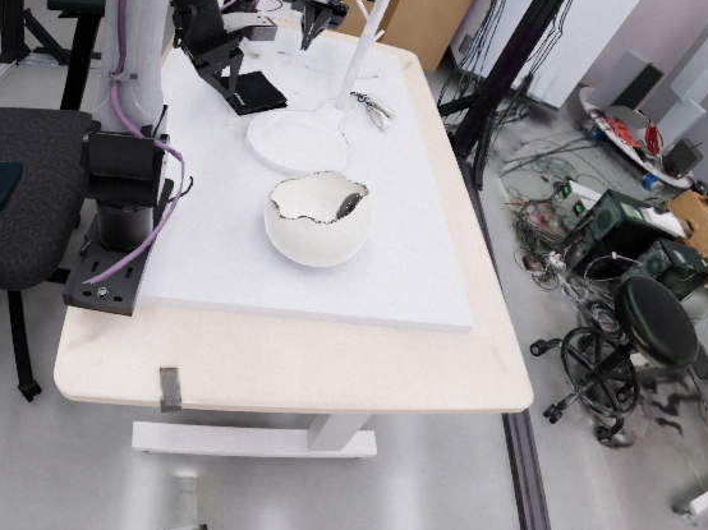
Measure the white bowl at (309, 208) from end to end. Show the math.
Actual size ~ 12.9 cm
Edge pixels: (267, 232), (372, 207)
Apparent size = sqrt((372 - 267)**2 + (232 - 207)**2) = 108 px
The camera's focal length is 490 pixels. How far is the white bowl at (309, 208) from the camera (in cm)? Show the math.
Distance from the camera = focal length * actual size / apparent size = 490 * 12.9 / 108 = 58.5 cm
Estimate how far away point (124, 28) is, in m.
0.286
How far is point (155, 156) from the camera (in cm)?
40.4
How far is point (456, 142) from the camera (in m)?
2.049
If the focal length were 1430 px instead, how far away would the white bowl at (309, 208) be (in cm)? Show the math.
Distance from the camera = focal length * actual size / apparent size = 1430 * 12.9 / 108 = 170.8 cm
